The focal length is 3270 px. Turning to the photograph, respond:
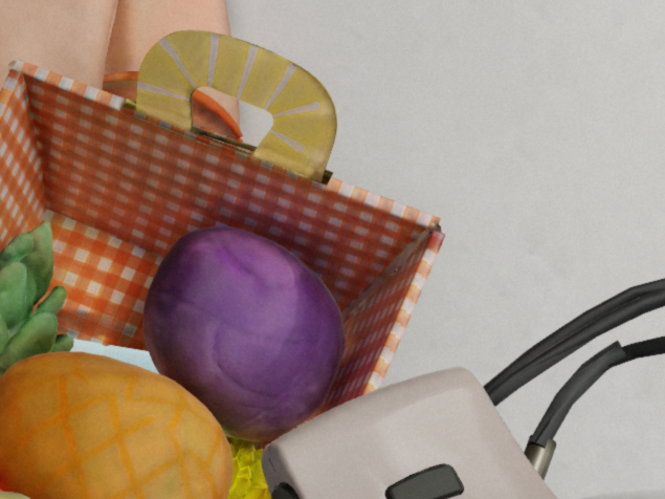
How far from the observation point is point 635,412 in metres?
1.350

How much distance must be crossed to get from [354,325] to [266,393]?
0.065 metres

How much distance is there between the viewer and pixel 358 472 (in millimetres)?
881

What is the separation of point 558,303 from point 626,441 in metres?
0.064

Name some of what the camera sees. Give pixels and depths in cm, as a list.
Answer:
- purple plush (234,346): 126.7 cm

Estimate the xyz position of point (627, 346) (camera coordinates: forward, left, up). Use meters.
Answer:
(0.956, -0.086, -0.028)

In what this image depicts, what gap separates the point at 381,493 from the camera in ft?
2.886

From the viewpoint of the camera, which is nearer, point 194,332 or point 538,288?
point 194,332

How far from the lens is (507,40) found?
1391 mm

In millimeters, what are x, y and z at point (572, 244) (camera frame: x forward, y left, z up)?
(1368, -100, 2)

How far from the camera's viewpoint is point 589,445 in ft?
4.415

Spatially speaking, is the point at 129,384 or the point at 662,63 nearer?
the point at 129,384

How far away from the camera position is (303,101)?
125.8cm

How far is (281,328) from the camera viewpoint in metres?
1.269

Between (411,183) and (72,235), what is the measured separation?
14.3 cm

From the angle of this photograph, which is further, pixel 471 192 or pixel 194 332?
pixel 471 192

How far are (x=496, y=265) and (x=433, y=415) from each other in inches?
18.69

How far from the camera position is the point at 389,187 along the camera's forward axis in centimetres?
137.1
